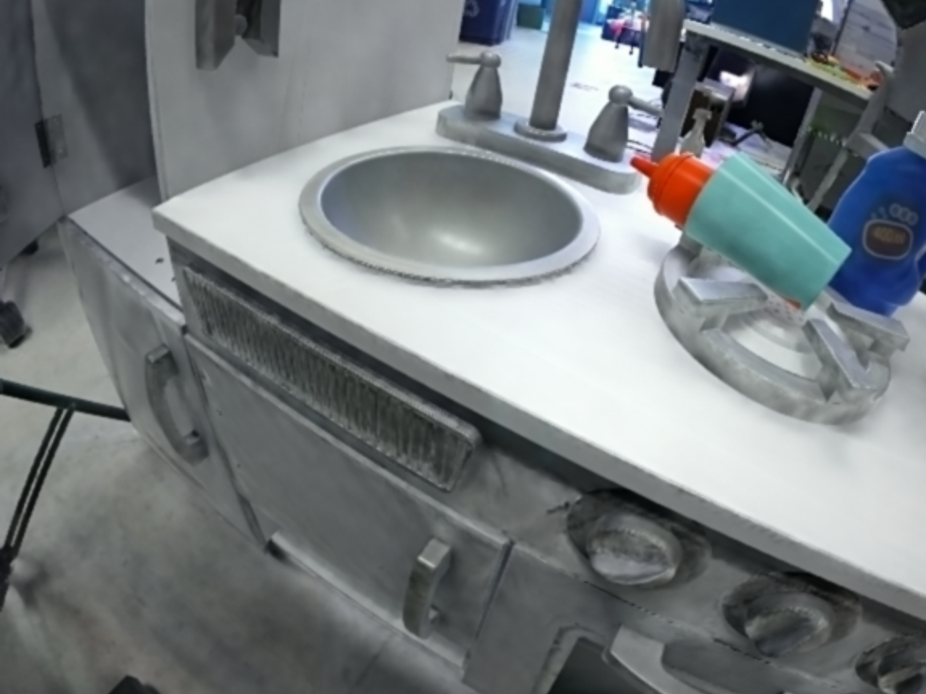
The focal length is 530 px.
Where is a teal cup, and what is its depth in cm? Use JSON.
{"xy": [752, 216], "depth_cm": 20.1}
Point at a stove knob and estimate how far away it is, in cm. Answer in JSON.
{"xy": [796, 619], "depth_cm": 16.0}
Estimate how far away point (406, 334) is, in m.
0.190
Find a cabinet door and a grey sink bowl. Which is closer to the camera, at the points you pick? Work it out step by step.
Cabinet door: at (351, 503), depth ~ 28.6 cm
Grey sink bowl: at (485, 223), depth ~ 34.5 cm
Depths: 28.6 < 34.5
Closer: cabinet door
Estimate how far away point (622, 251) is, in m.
0.270
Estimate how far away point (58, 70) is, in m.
0.283
